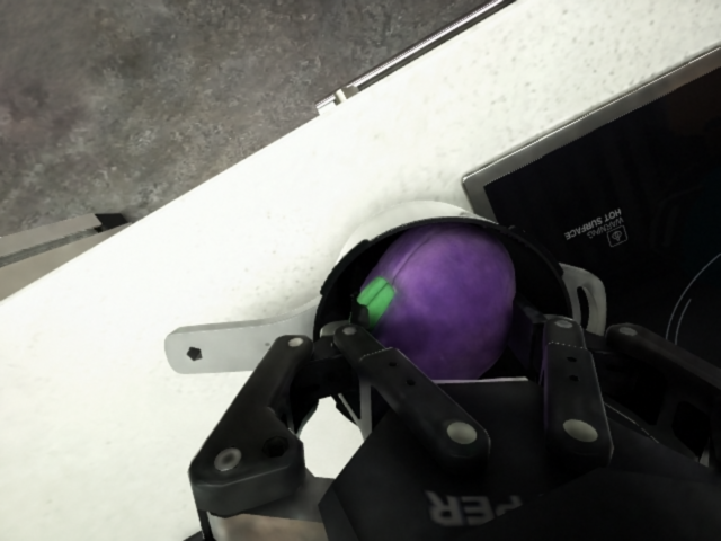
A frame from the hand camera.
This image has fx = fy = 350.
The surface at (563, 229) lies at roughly 22 centimetres from the camera.
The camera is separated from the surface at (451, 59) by 19 centimetres.
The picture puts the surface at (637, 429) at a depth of 27 centimetres.
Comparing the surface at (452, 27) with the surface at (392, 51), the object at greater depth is the surface at (392, 51).
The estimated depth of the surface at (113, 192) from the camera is 108 centimetres.
